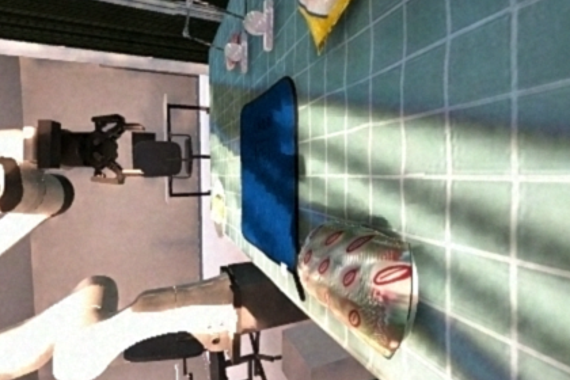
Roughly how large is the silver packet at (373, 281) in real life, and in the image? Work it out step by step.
Real size ≈ 12.8 cm
Endpoints: (313, 230), (415, 317)
Apparent size = √((415 − 313)² + (317 − 230)²) = 134 px
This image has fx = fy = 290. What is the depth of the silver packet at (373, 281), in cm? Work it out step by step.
Depth = focal length × real size ÷ apparent size = 290 × 12.8 ÷ 134 = 27.7 cm
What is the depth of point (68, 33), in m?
1.220
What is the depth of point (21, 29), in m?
1.184
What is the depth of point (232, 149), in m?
0.758
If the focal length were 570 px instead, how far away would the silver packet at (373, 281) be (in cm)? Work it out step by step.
Depth = focal length × real size ÷ apparent size = 570 × 12.8 ÷ 134 = 54.4 cm
